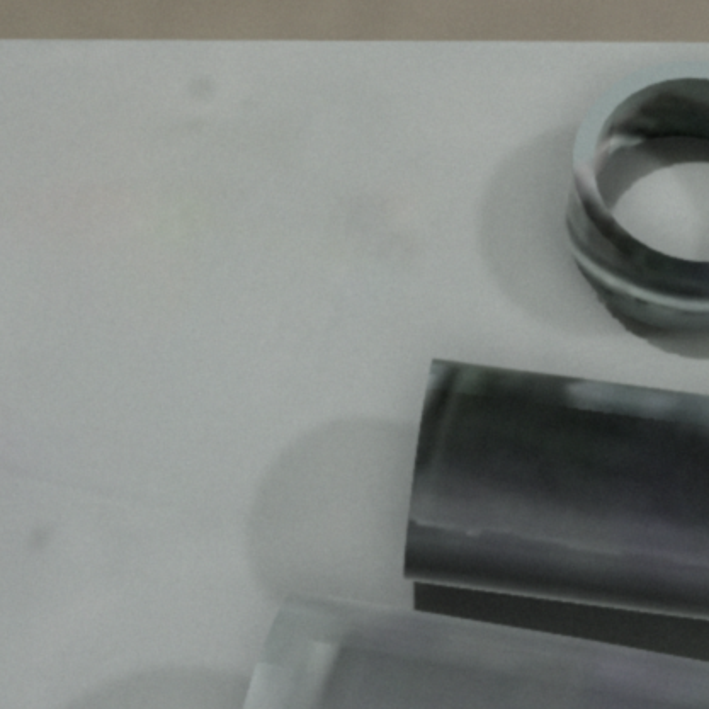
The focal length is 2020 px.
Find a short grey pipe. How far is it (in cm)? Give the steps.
Location: (607, 514)
Edge pixels: (653, 613), (682, 391)
Size in the image = sqrt((682 - 653)^2 + (613 - 391)^2) = 224 px
Actual size: about 2.1 cm
Distance from the camera = focal length * actual size / size in the image = 2020 * 2.1 / 224 = 18.9 cm
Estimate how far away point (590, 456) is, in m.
0.188
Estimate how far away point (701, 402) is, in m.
0.195
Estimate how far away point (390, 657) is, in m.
0.168
